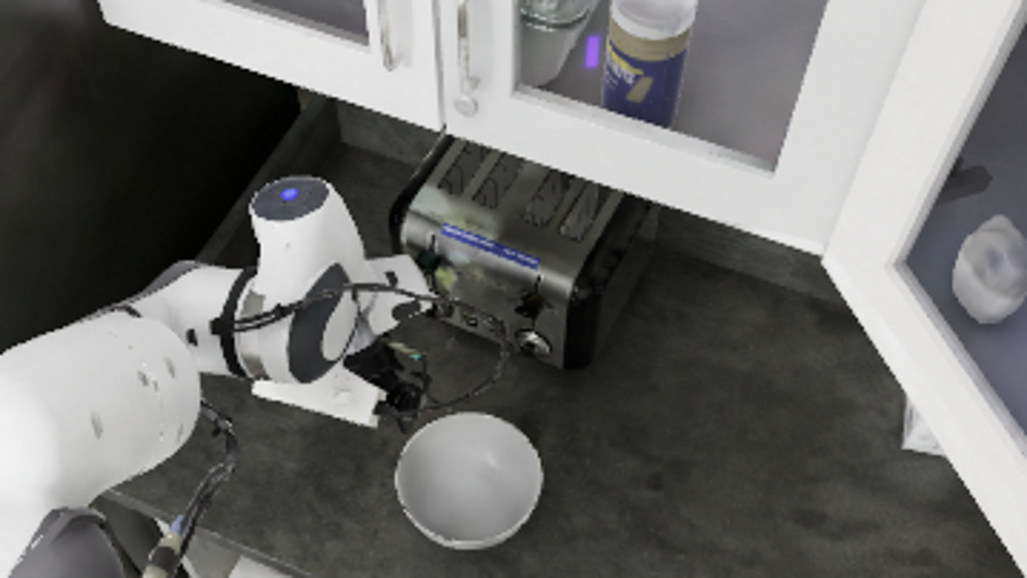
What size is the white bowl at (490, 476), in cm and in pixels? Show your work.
True size ≈ 16.7 cm
Edge pixels: (420, 529), (520, 429)
Size in pixels = sqrt((520 - 420)^2 + (529 - 429)^2) = 141 px
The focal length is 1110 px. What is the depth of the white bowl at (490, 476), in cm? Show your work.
Distance from the camera = focal length * true size / size in pixels = 1110 * 16.7 / 141 = 131.5 cm
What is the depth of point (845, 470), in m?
1.360
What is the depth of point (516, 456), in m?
1.344
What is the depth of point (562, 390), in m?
1.422
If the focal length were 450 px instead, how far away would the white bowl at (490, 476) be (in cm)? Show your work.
Distance from the camera = focal length * true size / size in pixels = 450 * 16.7 / 141 = 53.3 cm
